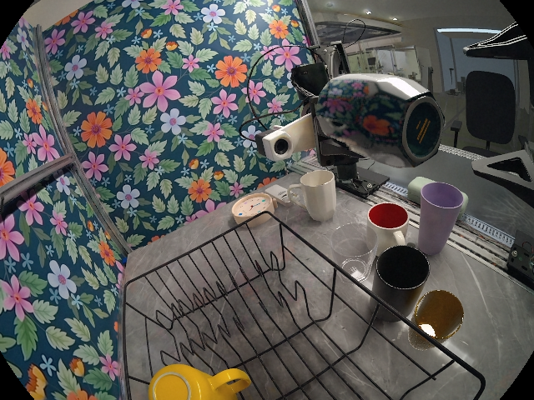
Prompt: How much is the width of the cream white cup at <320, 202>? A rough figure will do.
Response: About 12 centimetres

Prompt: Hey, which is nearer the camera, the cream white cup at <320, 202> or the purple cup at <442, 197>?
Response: The purple cup

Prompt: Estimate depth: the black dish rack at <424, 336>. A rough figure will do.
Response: About 14 centimetres

